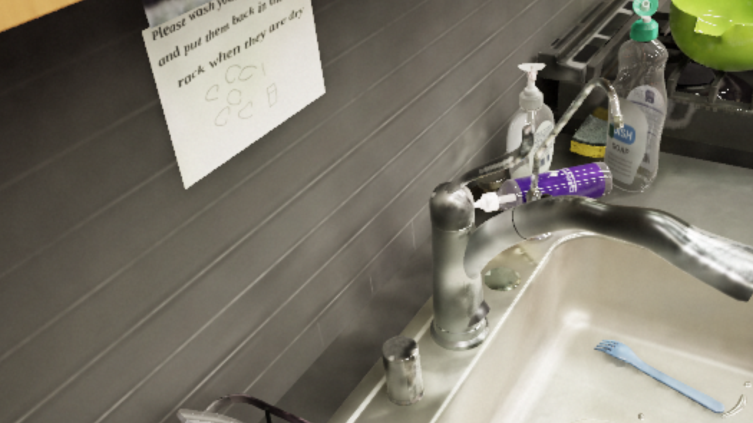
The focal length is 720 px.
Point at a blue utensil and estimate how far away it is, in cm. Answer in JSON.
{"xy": [700, 397], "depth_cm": 85.7}
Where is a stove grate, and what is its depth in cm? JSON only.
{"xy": [669, 89], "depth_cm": 101.2}
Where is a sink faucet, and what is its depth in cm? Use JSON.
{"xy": [706, 255], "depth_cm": 57.7}
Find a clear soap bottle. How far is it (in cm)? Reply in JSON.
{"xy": [637, 154], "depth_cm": 94.1}
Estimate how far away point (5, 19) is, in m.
0.11
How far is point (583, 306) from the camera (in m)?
0.98
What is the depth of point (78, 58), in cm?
44.1
